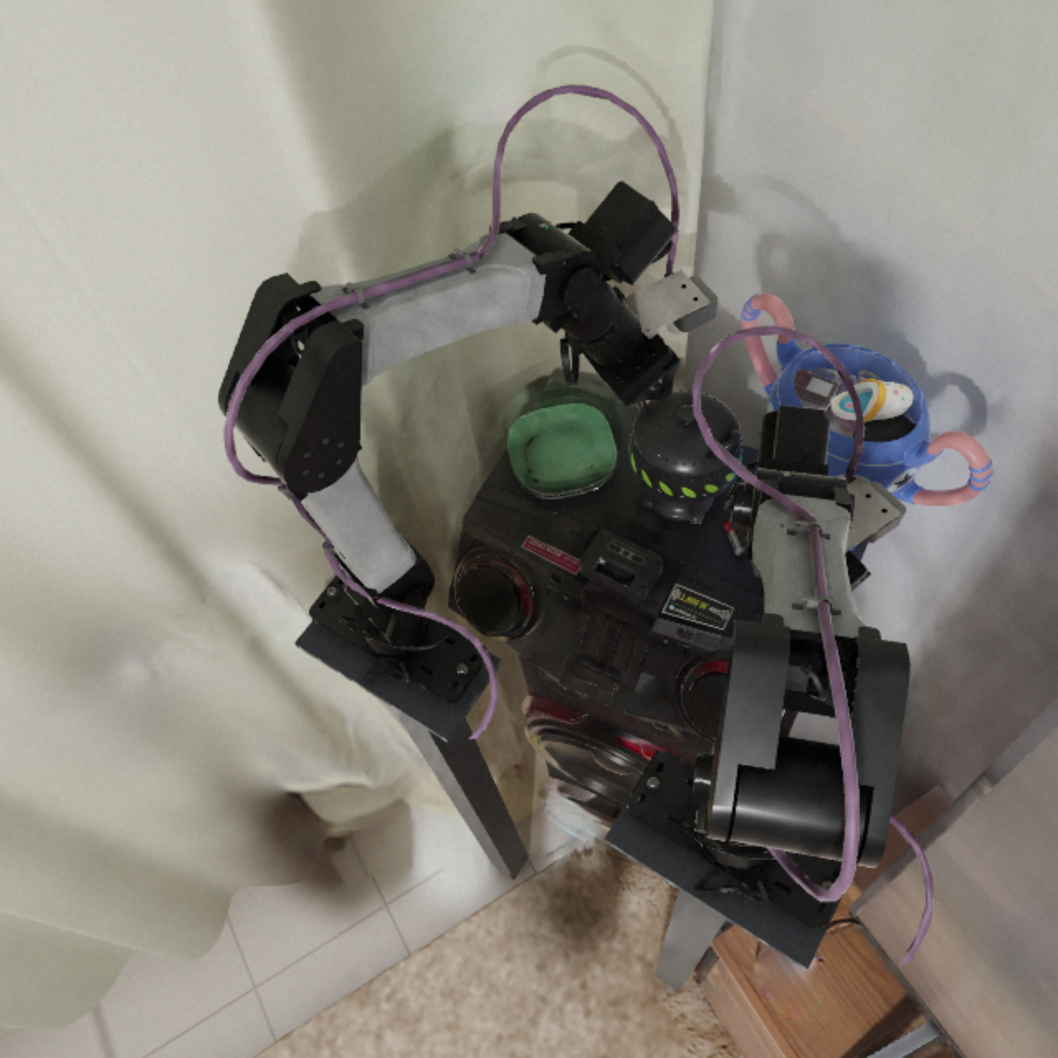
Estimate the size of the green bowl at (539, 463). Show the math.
Real span ≈ 13.3 cm
Edges: (510, 460), (612, 438)
Apparent span = √((612 − 510)² + (460 − 438)²) = 104 px
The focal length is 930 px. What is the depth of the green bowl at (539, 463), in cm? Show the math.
Depth = focal length × real span ÷ apparent span = 930 × 13.3 ÷ 104 = 118.9 cm
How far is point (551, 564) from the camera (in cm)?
112.6
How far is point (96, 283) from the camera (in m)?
0.70
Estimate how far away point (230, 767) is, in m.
1.52
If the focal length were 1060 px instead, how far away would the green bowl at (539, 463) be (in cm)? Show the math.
Depth = focal length × real span ÷ apparent span = 1060 × 13.3 ÷ 104 = 135.6 cm
